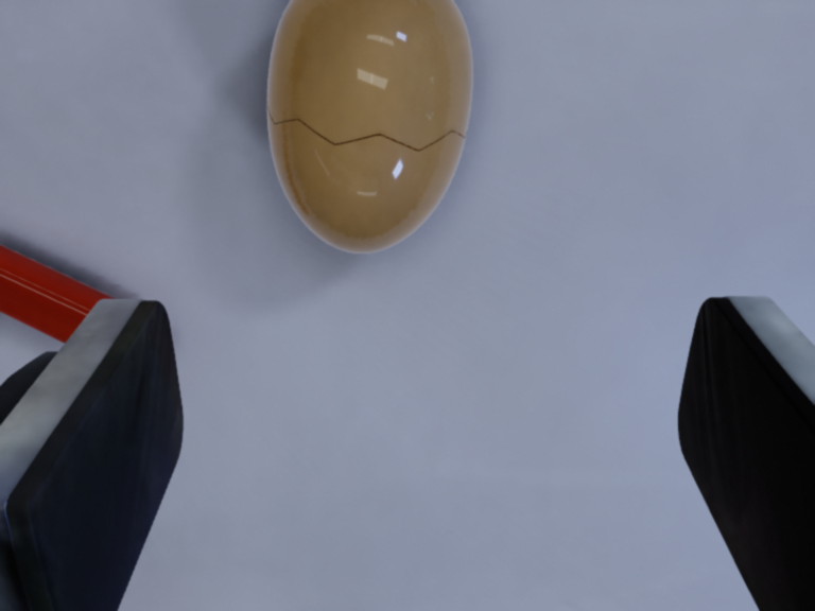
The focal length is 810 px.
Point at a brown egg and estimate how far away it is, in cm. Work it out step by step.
Location: (400, 191)
Edges: (278, 176), (443, 197)
Size in pixels = √((443 - 278)² + (197 - 176)²) = 166 px
True size ≈ 3.6 cm
Distance from the camera = focal length · true size / size in pixels = 810 · 3.6 / 166 = 17.6 cm
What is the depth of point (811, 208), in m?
0.215
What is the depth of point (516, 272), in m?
0.224
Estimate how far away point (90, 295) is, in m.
0.218
